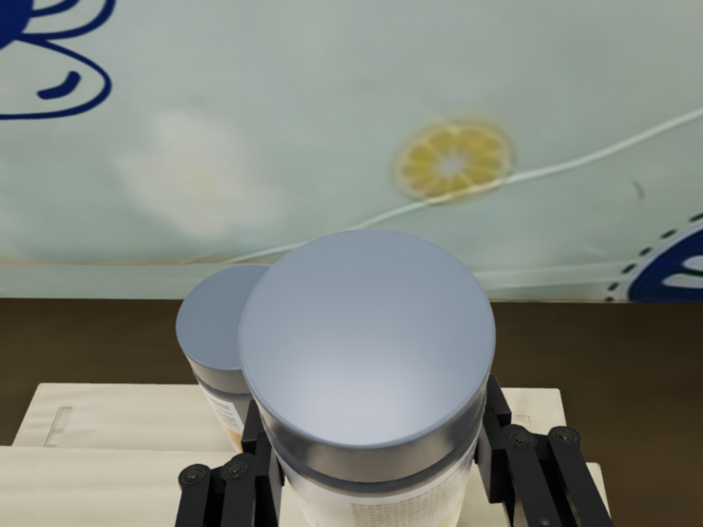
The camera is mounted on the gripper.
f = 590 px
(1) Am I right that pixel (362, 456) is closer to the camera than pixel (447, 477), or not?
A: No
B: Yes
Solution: B: Yes
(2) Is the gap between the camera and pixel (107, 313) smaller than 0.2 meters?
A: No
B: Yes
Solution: A: No
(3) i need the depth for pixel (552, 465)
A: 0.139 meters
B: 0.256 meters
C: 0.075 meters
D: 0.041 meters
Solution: A: 0.139 meters
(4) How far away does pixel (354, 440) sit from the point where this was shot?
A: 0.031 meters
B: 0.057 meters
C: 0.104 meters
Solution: C: 0.104 meters
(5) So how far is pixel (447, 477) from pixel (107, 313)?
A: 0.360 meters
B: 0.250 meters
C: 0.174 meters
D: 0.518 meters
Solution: A: 0.360 meters
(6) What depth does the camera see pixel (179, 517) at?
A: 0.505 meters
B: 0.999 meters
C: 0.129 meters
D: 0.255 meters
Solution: C: 0.129 meters
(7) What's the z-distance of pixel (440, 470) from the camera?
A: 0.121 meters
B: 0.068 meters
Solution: A: 0.121 meters
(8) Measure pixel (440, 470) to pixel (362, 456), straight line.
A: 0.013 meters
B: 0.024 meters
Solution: B: 0.024 meters
